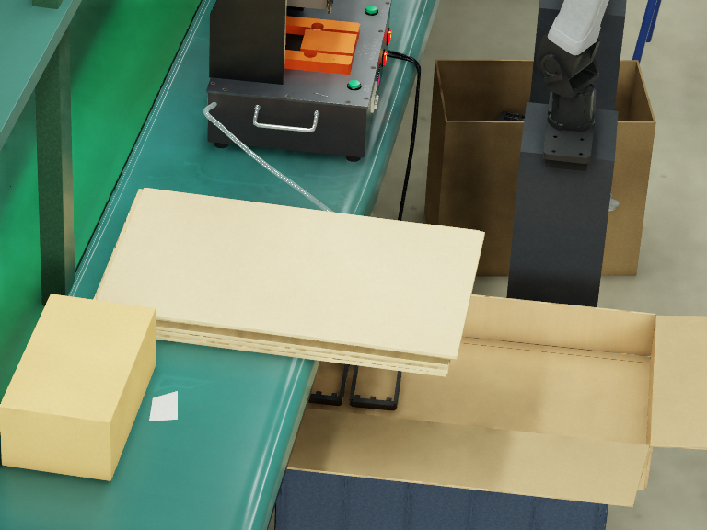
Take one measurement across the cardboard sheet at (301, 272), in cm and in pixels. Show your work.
Real size ≈ 48.5 cm
Opposite edges: (118, 248), (471, 295)
Apparent size = √((471 - 118)² + (295 - 248)²) = 356 px
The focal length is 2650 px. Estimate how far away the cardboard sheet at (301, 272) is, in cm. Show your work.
Distance from the camera = focal length × real size / apparent size = 2650 × 48.5 / 356 = 361.0 cm
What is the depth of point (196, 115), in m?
3.97
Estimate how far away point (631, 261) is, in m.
4.94
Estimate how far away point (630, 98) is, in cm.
497.9
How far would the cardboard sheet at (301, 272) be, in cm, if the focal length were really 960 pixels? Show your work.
Distance from the camera = focal length × real size / apparent size = 960 × 48.5 / 356 = 130.8 cm
